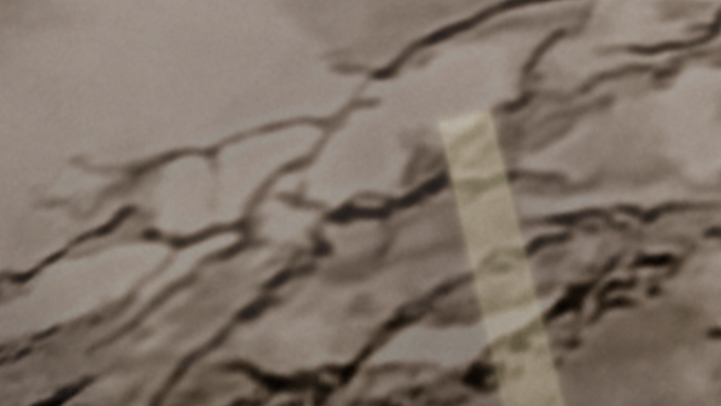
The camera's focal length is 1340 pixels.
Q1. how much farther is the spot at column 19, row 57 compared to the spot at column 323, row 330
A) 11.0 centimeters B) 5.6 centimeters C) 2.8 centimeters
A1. C

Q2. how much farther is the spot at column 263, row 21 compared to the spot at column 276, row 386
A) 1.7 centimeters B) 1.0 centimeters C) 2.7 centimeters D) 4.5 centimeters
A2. C

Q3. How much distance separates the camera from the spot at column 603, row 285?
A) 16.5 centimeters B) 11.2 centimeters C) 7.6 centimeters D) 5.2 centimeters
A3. A

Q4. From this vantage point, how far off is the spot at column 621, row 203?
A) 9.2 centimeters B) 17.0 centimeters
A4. B

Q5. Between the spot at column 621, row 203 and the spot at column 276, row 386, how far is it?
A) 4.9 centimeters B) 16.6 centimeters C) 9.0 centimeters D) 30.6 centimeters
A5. A

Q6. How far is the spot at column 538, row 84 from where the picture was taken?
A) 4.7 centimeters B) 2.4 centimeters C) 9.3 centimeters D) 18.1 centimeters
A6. D

